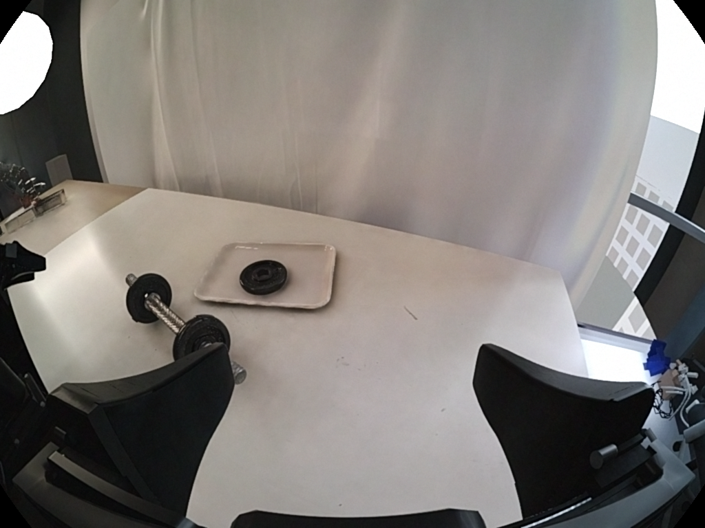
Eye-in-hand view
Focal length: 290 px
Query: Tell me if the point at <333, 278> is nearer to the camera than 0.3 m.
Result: no
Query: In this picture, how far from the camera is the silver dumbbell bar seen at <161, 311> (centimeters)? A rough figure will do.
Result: 38 cm
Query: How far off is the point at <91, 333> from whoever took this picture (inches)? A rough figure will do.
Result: 15 in
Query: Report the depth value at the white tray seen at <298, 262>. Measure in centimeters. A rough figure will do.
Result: 58 cm
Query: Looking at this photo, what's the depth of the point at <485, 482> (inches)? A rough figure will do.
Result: 10 in
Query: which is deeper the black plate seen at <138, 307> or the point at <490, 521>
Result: the black plate seen at <138, 307>
